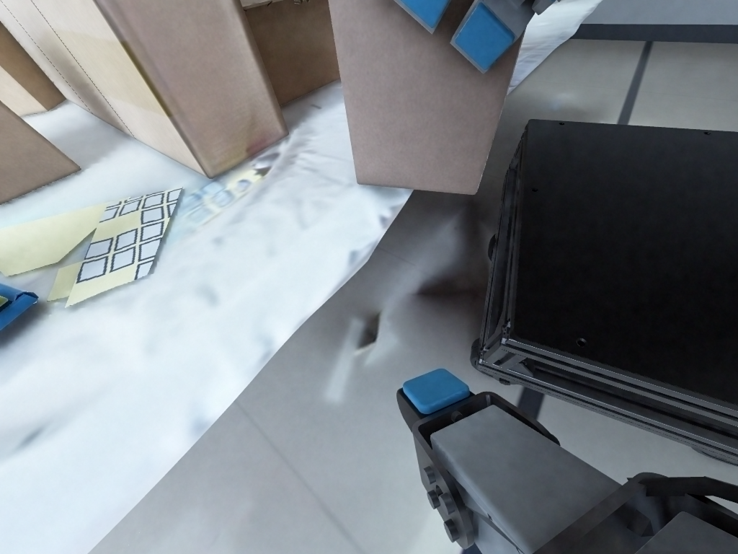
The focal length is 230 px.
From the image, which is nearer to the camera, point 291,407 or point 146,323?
point 146,323

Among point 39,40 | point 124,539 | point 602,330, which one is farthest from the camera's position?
point 124,539

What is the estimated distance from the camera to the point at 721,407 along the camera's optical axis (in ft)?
0.641

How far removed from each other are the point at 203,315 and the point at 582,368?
354mm

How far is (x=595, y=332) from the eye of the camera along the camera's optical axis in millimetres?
227

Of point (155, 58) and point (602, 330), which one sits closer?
point (155, 58)

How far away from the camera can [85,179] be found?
292 mm

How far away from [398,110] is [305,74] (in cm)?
32.8

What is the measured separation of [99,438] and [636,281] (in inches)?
18.37

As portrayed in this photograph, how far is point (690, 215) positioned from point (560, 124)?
0.289 meters

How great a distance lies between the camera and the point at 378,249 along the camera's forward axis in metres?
0.806

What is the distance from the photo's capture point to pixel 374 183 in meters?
0.224

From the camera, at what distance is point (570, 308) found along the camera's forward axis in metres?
0.244

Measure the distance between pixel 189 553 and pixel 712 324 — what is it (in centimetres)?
83.1

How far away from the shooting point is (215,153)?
0.826 feet

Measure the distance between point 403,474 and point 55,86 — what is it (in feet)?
3.658

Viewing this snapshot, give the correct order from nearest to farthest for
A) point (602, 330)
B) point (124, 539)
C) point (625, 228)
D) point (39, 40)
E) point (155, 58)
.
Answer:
point (155, 58) → point (602, 330) → point (625, 228) → point (39, 40) → point (124, 539)

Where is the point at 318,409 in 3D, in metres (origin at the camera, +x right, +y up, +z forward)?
(-0.119, -0.310, 0.538)

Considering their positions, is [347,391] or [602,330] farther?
[347,391]

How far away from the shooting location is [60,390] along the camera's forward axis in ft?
0.453

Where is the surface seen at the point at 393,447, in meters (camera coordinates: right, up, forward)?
(0.051, -0.360, 0.484)

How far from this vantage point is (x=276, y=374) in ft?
1.944

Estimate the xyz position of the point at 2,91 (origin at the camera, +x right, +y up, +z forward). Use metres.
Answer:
(-0.711, 0.359, 0.445)
